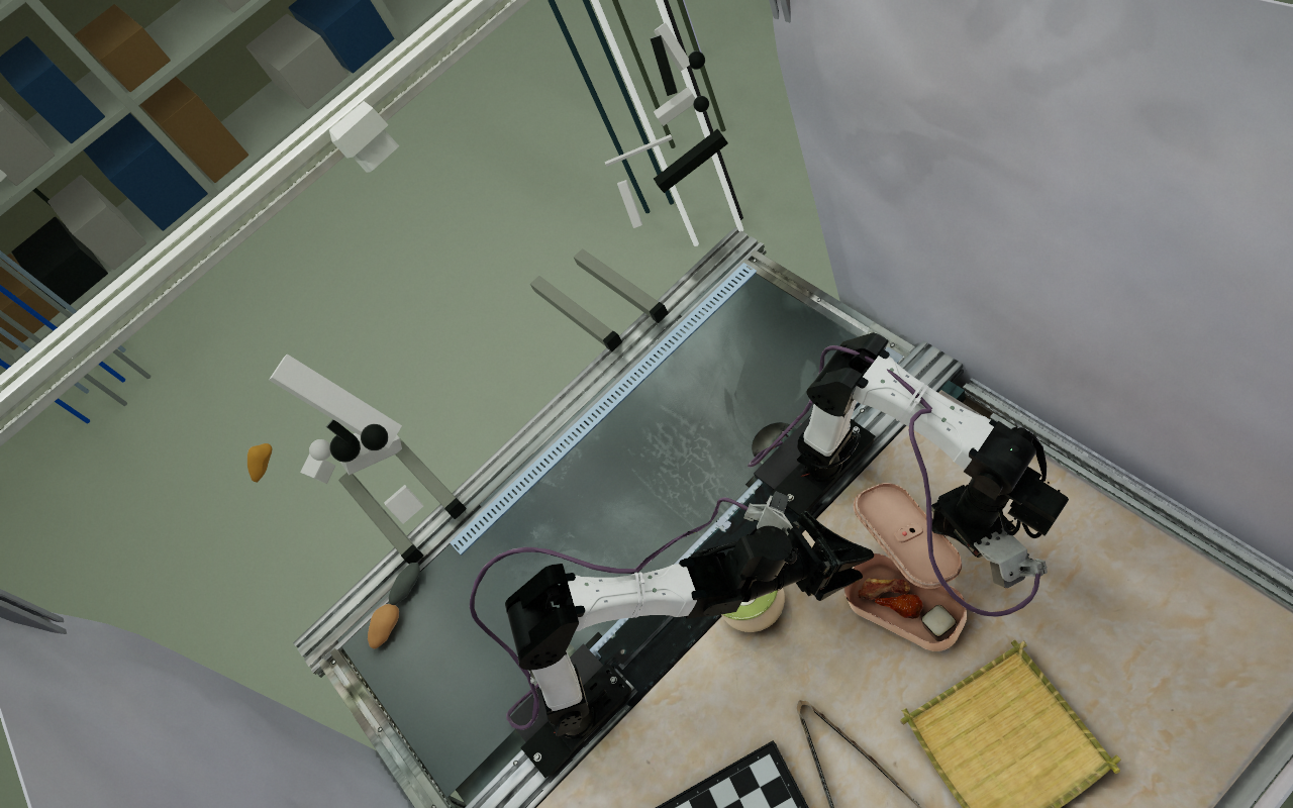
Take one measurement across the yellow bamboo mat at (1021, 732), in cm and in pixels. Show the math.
Physical span ≈ 21.5 cm
Endpoints: (947, 786), (1065, 701)
Span in pixels = √((1065 - 947)² + (786 - 701)²) = 145 px
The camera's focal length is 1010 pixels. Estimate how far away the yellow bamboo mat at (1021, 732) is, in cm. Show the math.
Distance = focal length · physical span / span in pixels = 1010 · 21.5 / 145 = 149.8 cm
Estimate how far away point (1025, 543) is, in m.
1.631
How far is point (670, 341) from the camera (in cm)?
208.6
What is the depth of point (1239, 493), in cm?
147.2
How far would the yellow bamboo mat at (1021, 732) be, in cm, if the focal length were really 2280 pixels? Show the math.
Distance = focal length · physical span / span in pixels = 2280 · 21.5 / 145 = 338.1 cm
